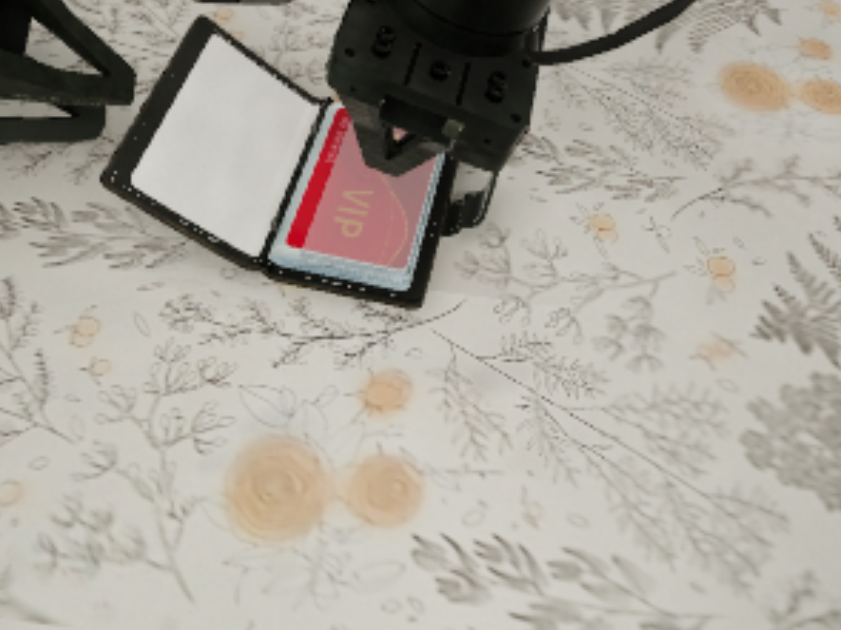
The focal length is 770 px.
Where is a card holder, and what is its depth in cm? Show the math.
Location: (212, 121)
Edge pixels: (145, 100), (435, 255)
Size in pixels = √((435 − 145)² + (255 − 100)²) = 329 px
Real size ≈ 14.2 cm
Distance from the camera = focal length × real size ÷ size in pixels = 770 × 14.2 ÷ 329 = 33.2 cm
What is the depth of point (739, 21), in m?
0.463
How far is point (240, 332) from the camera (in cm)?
32.4
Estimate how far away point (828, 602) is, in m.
0.278
